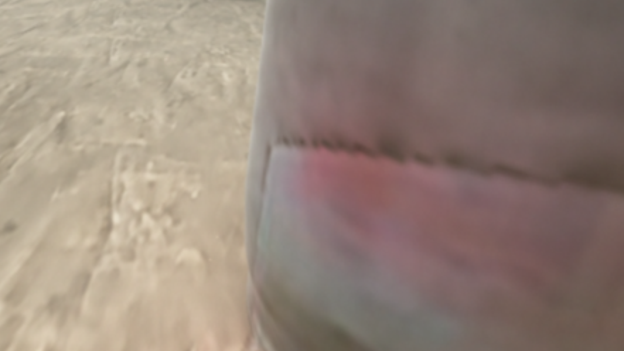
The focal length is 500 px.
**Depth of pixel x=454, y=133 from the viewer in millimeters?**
189

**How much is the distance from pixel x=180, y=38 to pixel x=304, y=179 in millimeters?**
862

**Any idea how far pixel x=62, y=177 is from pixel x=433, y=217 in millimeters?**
410

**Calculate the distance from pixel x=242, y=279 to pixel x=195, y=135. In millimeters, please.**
269

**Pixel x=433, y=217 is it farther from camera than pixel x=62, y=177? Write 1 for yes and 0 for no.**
0

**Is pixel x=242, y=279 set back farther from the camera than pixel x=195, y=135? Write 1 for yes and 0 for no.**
0

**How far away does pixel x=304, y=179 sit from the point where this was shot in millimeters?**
242

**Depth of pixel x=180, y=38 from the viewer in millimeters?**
1006

